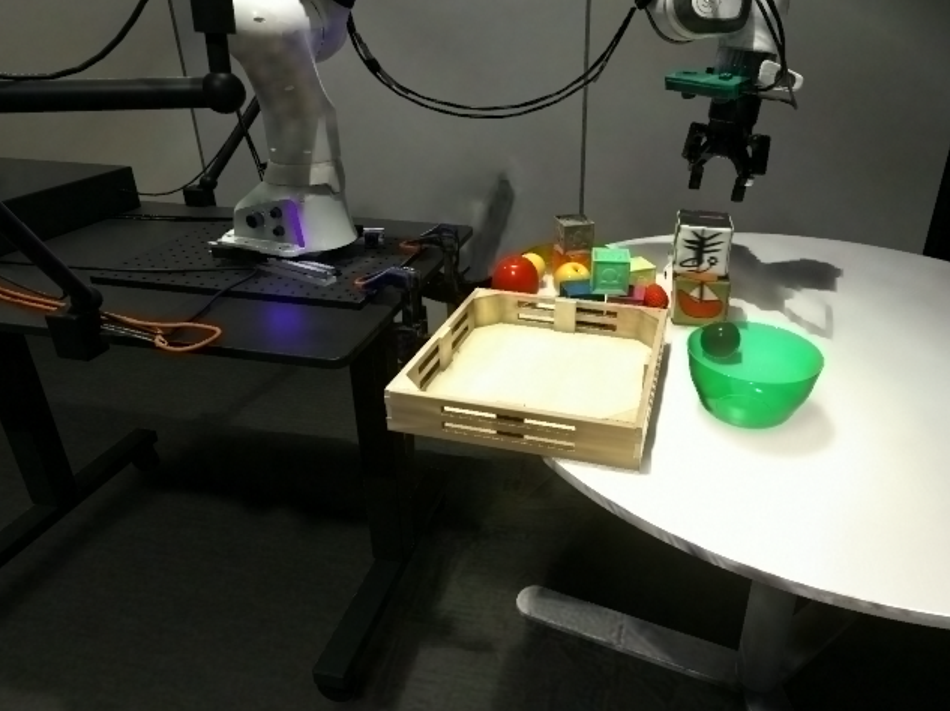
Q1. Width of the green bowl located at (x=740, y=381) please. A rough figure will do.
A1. 5 inches

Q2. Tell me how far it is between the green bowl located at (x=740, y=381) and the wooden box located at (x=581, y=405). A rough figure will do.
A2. 8 inches

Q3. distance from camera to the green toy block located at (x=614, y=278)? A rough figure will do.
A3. 38 inches

